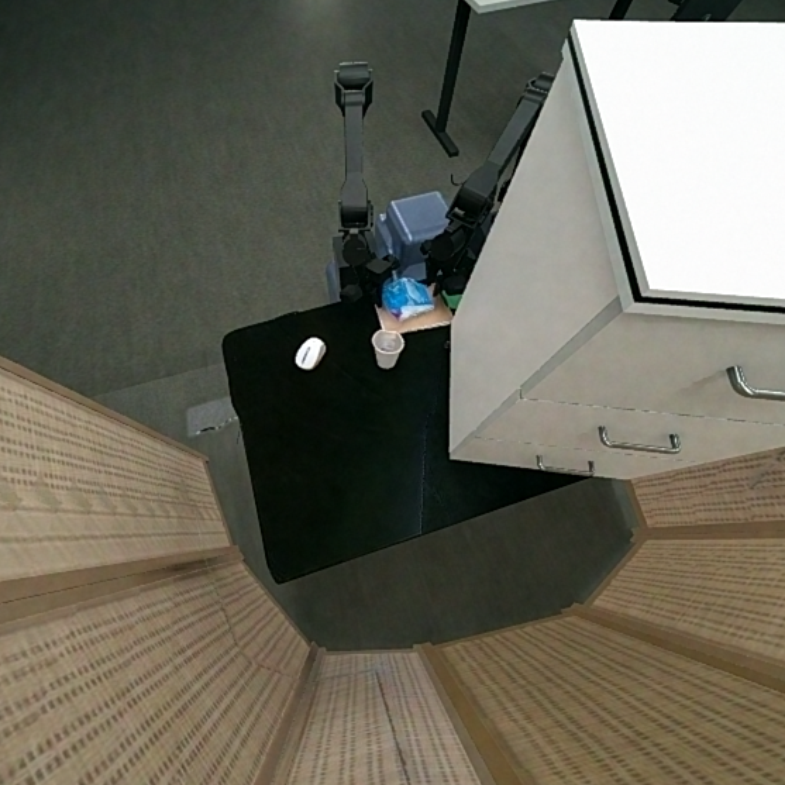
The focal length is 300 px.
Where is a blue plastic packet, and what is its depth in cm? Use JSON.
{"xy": [399, 292], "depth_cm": 85.3}
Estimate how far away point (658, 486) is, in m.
1.228
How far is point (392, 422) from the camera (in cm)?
77.5
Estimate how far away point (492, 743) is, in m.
0.630
